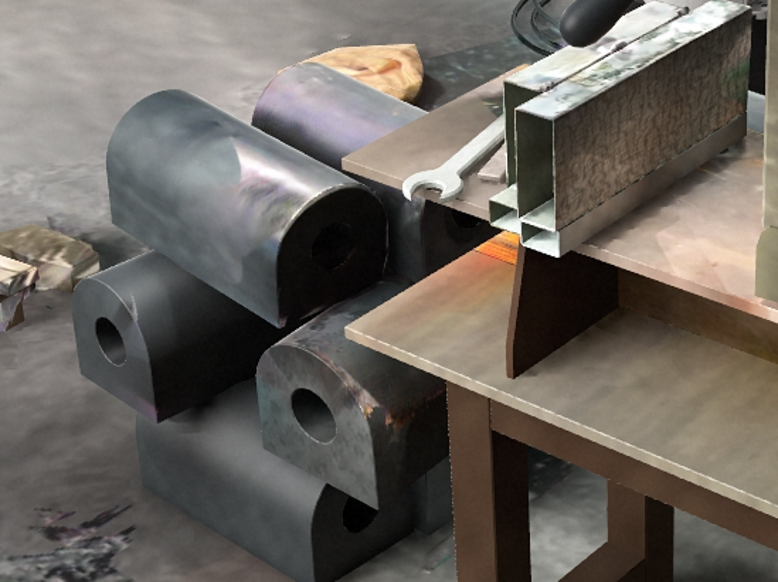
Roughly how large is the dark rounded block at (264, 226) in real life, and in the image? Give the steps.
True size ~ 33.4 cm
Edge pixels: (109, 143), (373, 284)
Size in pixels = sqrt((373 - 109)**2 + (284 - 143)**2) = 299 px
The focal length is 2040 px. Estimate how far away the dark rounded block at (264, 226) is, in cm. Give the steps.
Distance = focal length * true size / size in pixels = 2040 * 33.4 / 299 = 227.9 cm
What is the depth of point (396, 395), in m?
2.04
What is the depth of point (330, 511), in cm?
211.7
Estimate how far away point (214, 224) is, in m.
2.09
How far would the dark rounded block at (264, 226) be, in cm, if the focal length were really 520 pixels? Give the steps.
Distance = focal length * true size / size in pixels = 520 * 33.4 / 299 = 58.1 cm
